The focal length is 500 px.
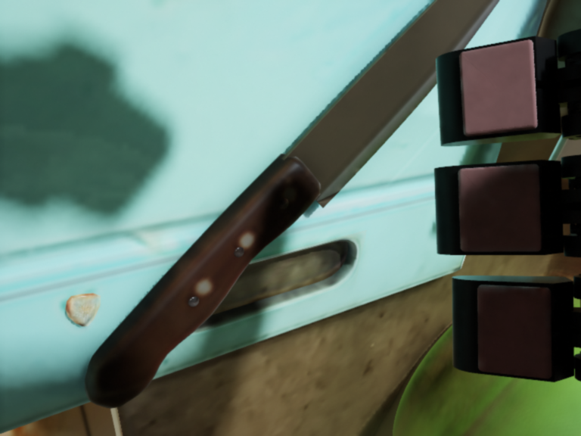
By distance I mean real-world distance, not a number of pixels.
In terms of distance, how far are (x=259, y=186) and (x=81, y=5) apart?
90 mm

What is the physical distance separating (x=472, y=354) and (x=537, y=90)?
0.074m

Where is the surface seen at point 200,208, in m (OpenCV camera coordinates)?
(-0.037, -0.004, 0.206)

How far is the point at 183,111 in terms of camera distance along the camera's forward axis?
0.599ft

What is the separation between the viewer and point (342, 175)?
22.9 cm

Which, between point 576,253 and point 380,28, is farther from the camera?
point 380,28

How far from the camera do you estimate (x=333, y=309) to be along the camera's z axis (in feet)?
0.948

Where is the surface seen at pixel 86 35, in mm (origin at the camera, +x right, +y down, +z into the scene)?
(-62, -56, 154)

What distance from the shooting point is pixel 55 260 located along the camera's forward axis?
0.182 metres

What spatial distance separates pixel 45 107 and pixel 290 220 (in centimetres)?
10.3

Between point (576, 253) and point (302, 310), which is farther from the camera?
point (302, 310)

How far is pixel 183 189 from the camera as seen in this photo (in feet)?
0.648

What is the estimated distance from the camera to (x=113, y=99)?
0.167m

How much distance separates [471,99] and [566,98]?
0.025 m

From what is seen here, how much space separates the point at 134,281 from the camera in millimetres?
205

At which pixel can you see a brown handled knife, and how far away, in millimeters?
[290,181], 206 millimeters

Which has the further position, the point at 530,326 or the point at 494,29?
the point at 494,29

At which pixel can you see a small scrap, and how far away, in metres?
[86, 309], 0.196 metres

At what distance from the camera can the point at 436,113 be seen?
25.9 centimetres
